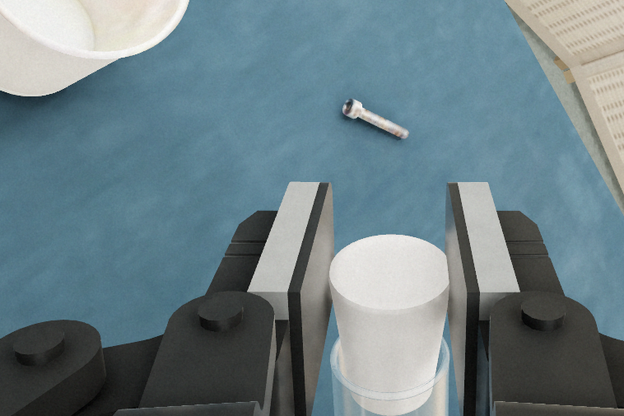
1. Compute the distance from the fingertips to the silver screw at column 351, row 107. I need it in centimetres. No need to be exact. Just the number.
29
